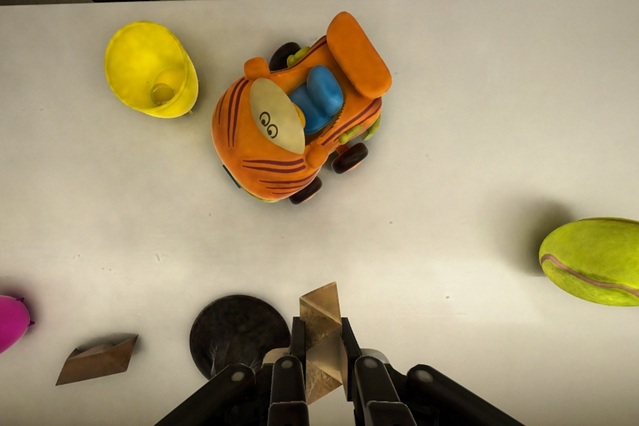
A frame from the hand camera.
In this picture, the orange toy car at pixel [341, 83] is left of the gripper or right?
right
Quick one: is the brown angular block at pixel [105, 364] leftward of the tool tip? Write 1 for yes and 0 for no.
1
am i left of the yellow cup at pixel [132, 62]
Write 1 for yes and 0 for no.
0
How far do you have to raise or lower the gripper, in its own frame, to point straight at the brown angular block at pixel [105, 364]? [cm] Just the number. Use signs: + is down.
5.7
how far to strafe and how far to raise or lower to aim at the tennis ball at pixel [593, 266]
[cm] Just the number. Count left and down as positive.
(-18.1, -3.7)
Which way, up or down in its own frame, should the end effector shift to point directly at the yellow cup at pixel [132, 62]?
up
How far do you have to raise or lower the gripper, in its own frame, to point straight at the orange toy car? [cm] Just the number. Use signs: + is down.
-15.1
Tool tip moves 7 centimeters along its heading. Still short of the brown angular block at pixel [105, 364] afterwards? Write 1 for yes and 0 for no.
0
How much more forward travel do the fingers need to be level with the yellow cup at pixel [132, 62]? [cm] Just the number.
5.1
